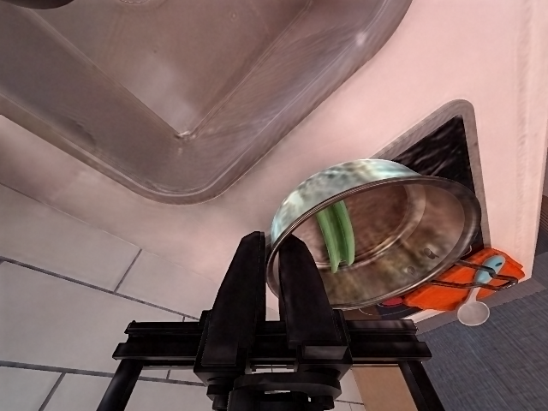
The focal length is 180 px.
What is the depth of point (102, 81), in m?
0.129
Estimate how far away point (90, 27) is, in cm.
11.8
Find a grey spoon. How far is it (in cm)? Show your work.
Pixel: (476, 316)
Endpoints: (455, 314), (483, 303)
Size in pixels = √((483 - 455)² + (314 - 303)²) = 30 px
Real size ≈ 3.8 cm
Distance from the camera = focal length · real size / size in pixels = 180 · 3.8 / 30 = 22.8 cm
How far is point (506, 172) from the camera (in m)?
0.141
